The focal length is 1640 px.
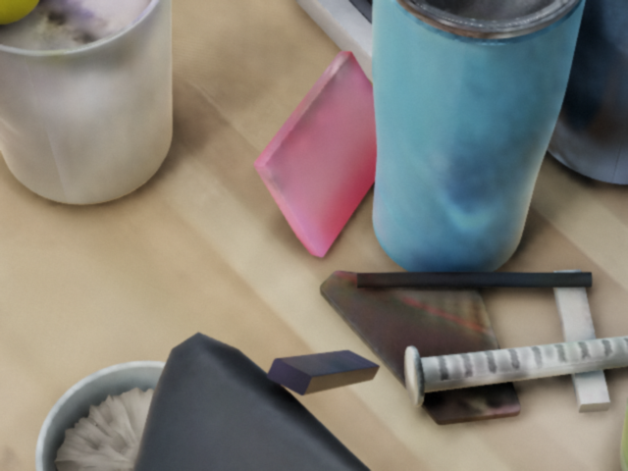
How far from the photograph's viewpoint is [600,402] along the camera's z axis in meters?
0.706

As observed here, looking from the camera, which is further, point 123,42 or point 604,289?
point 604,289

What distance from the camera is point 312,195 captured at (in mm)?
747

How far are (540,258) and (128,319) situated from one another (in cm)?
19.2

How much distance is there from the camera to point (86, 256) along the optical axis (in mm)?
760

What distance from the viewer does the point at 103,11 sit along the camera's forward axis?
70.7 centimetres

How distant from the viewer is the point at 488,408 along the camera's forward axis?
0.707 m

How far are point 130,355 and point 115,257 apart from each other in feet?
0.178

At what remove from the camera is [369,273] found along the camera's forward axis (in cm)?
74.0

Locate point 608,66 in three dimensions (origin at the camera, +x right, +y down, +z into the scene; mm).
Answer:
(129, -74, 716)

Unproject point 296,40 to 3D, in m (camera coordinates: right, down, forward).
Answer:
(-0.009, -0.100, 0.839)

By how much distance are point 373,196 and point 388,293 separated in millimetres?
60

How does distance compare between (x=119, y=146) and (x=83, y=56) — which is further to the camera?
(x=119, y=146)

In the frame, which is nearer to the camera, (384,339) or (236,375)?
(236,375)

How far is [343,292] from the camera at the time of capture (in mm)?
742

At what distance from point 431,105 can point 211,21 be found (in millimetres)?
232

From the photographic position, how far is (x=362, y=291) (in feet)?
2.435

